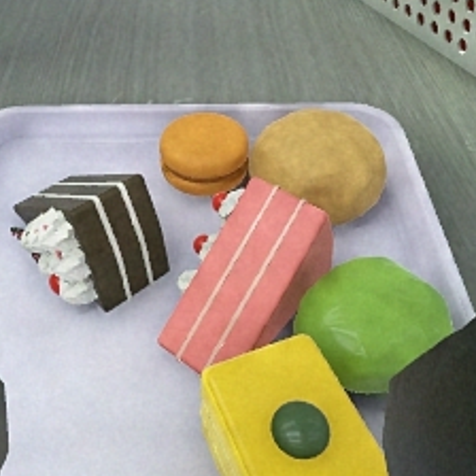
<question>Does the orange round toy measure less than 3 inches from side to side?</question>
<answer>yes</answer>
